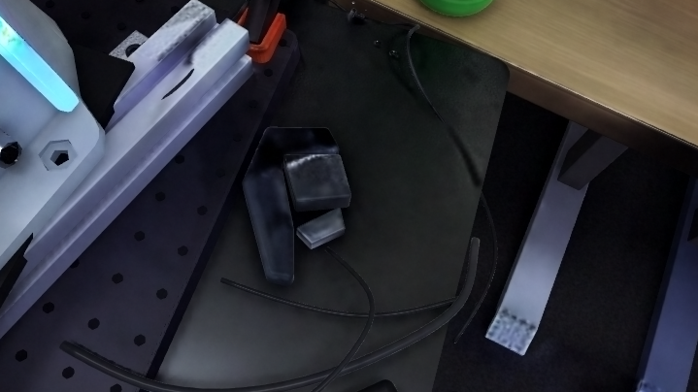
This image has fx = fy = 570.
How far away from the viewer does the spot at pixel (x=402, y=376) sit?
Roughly 12.1 in.
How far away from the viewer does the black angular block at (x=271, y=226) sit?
Roughly 12.5 in.
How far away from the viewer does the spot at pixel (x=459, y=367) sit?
Roughly 40.4 in.
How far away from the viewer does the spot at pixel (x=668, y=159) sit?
Roughly 16.3 in.
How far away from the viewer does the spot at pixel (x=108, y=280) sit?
Roughly 11.8 in.
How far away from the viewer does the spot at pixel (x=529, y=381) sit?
Roughly 40.5 in.
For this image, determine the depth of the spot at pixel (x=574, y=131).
Roughly 47.2 in.
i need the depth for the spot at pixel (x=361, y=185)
Roughly 13.8 in.
